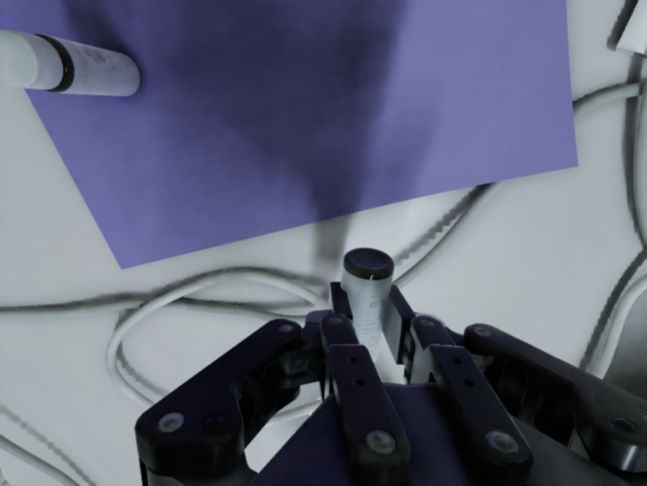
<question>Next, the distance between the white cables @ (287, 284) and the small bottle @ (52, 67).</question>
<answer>0.174 m</answer>
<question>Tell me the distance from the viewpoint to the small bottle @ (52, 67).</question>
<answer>0.142 m</answer>
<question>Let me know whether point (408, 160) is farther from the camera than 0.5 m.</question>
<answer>No</answer>
